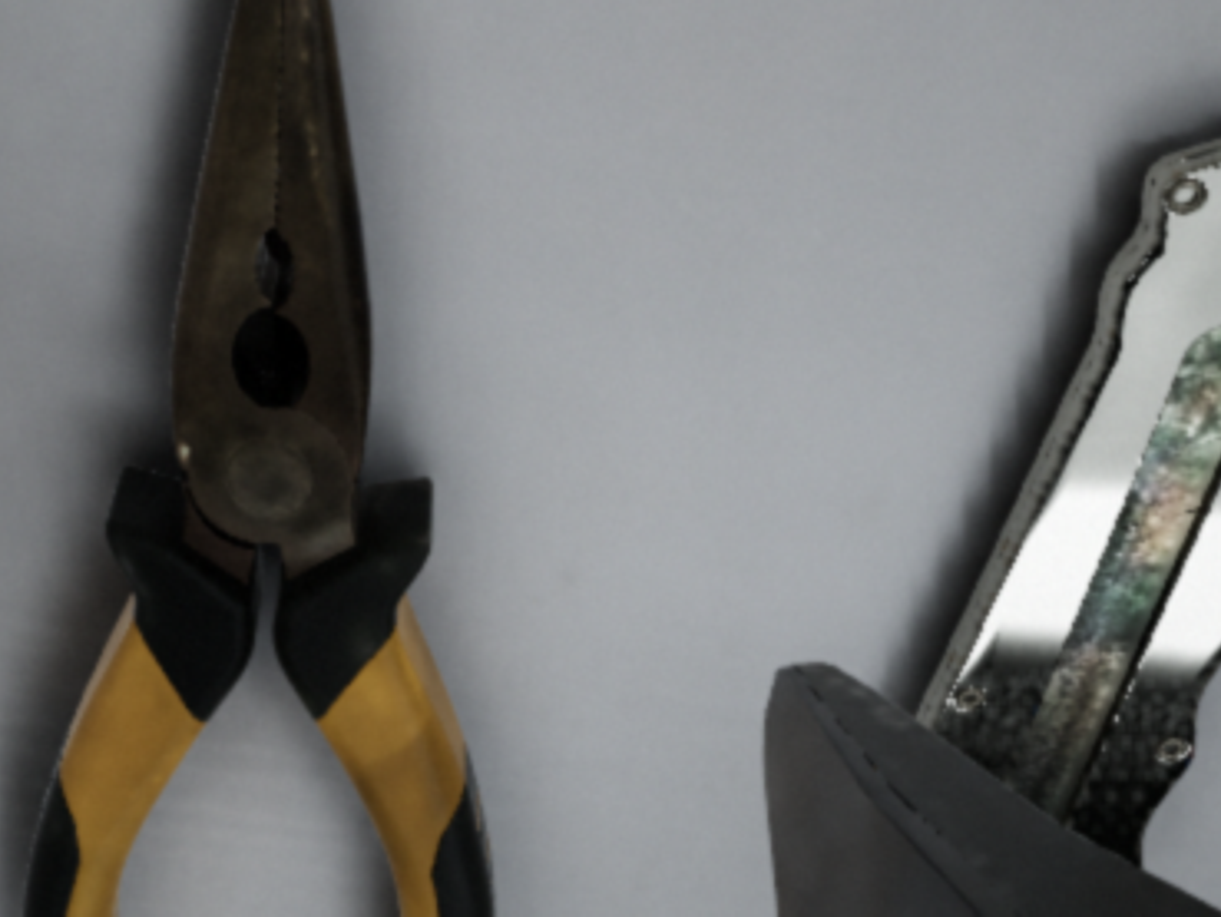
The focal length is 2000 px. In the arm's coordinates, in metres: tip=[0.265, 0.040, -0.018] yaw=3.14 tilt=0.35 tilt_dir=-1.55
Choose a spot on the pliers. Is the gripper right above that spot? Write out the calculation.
Pliers: pixel (170, 670)
Going straight down, the gripper lands at: (355, 263)
Offset right in the picture: about -0.020 m
Offset up in the picture: about -0.047 m
Picture right, in the arm's axes = (cos(yaw), sin(yaw)) = (cos(3.14), sin(3.14)) = (-1.000, 0.002)
Picture up, in the arm's axes = (-sin(yaw), cos(yaw)) = (-0.002, -1.000)
Move = offset right * picture right + offset up * picture up = -0.020 * (-1.000, 0.002) + (-0.047) * (-0.002, -1.000) = (0.020, 0.047) m
Target = tip + move = (0.265, 0.040) + (0.020, 0.047) = (0.285, 0.087) m
Length of the move = sqrt(0.020^2 + 0.047^2) = 0.051 m
Lined up (within 0.02 m)? 0.051 >= 0.02, so no
